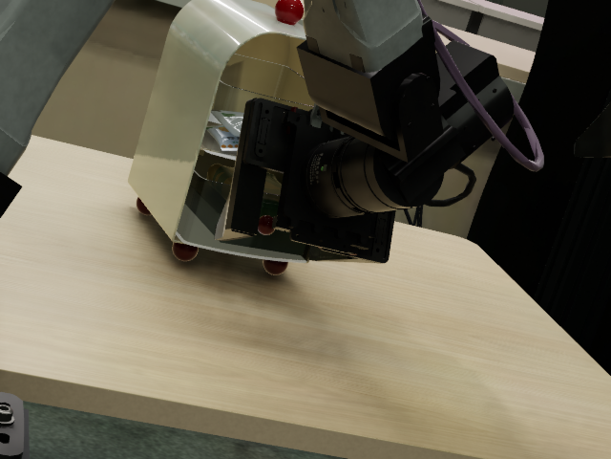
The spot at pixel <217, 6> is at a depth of 1092 millimeters.
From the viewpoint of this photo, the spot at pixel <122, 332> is 878 millimeters away.
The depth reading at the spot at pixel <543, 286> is 2449 millimeters.
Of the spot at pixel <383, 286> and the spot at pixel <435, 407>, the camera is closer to the spot at pixel <435, 407>.
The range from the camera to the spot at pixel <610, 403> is 1050 millimeters.
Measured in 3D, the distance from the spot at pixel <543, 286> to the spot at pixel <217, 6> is 1493 millimeters.
